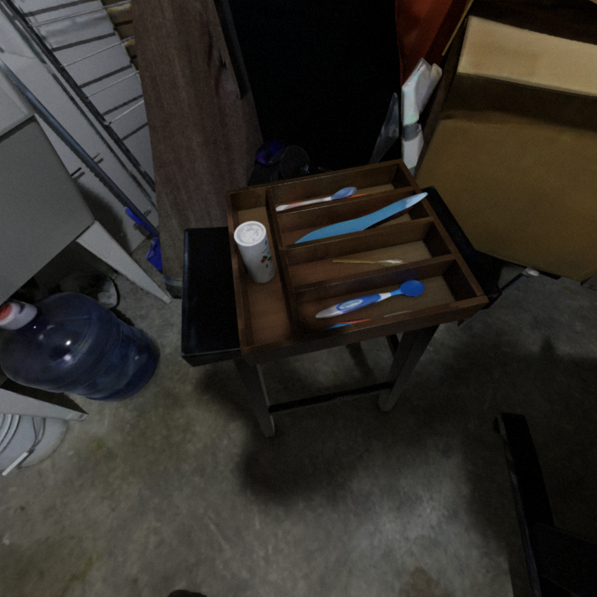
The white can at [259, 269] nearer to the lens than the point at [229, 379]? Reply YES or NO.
YES.

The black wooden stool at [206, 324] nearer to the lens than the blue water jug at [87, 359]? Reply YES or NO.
YES.

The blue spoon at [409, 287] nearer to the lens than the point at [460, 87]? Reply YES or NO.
YES.

